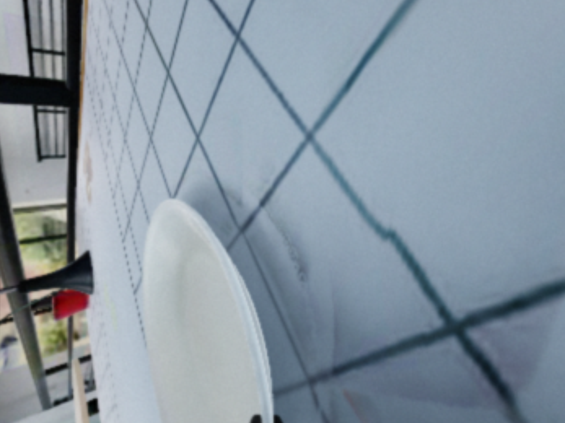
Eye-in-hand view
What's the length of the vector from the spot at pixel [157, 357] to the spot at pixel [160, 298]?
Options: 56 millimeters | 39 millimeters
39 millimeters
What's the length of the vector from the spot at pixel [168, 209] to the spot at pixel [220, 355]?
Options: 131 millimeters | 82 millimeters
82 millimeters
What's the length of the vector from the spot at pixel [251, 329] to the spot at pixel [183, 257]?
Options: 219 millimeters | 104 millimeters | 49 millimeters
104 millimeters
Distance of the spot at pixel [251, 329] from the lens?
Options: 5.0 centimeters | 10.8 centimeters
10.8 centimeters
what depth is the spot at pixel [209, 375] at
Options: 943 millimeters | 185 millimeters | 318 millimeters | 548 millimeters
185 millimeters
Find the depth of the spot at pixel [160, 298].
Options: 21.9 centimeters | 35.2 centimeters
21.9 centimeters
